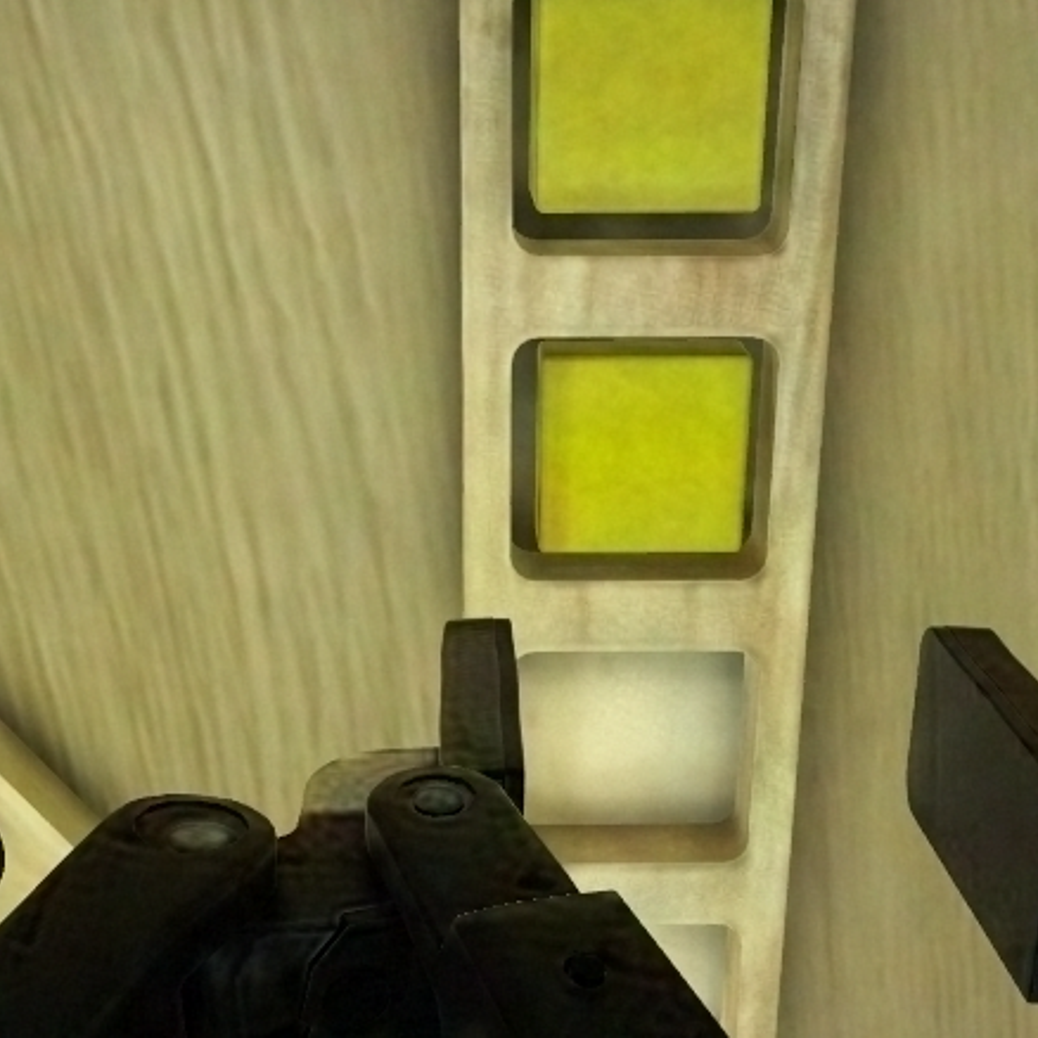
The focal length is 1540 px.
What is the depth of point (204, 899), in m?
0.106
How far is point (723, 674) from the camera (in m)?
0.255
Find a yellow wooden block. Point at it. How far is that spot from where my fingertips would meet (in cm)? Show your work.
Where the fingertips would meet: pixel (705, 695), depth ≈ 17.0 cm
Yellow wooden block: pixel (660, 95), depth ≈ 20.8 cm
Ahead = object depth − fingertip depth = 20.8 − 17.0 = 3.8 cm
Right of the fingertips ≈ 0.0 cm
Down from the fingertips ≈ -7.5 cm
Straight-line distance = √(ahead² + right² + down²) = √(3.8² + 0.0² + (-7.5)²) = 8.4 cm
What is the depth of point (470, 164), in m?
0.216
